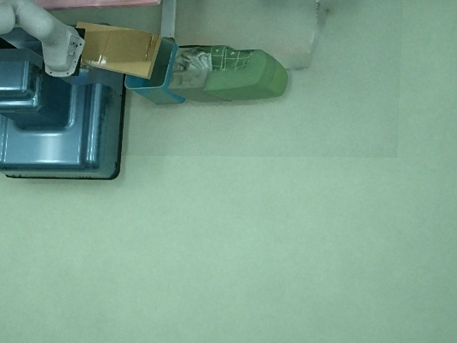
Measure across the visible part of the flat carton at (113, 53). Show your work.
Real size: about 20.3 cm
Opposite edges: (110, 70), (120, 27)
Size in the image = sqrt((120 - 110)^2 + (70 - 27)^2) = 44 px
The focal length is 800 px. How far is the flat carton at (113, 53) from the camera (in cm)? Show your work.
Distance = focal length * real size / size in the image = 800 * 20.3 / 44 = 369.1 cm
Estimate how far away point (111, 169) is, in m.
3.779
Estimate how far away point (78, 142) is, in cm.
369.7
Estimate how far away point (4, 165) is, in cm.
381.6
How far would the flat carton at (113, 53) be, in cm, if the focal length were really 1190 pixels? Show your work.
Distance = focal length * real size / size in the image = 1190 * 20.3 / 44 = 549.0 cm
